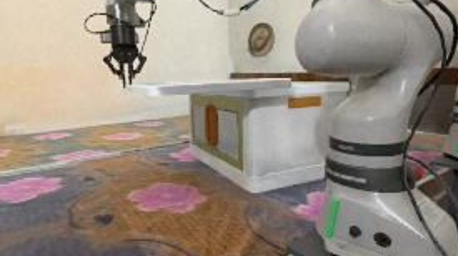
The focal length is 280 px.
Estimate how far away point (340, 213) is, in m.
0.46
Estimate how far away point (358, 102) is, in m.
0.45
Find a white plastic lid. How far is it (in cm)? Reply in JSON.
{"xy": [160, 92], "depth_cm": 56.4}
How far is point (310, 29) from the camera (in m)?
0.39
